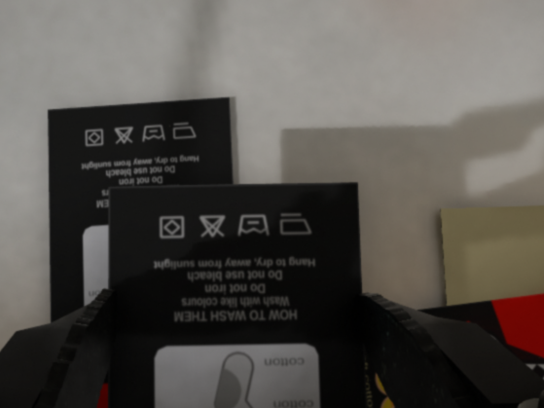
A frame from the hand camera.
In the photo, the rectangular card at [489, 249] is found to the right of the gripper.
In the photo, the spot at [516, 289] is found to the right of the gripper.
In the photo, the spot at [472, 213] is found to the right of the gripper.
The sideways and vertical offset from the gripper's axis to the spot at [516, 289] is 102 millimeters right and 13 millimeters down.
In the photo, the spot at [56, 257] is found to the left of the gripper.
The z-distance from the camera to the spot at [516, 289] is 179 millimeters.
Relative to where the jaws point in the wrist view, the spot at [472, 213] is 12 millimeters up.
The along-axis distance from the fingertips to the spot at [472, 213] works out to 51 millimeters.
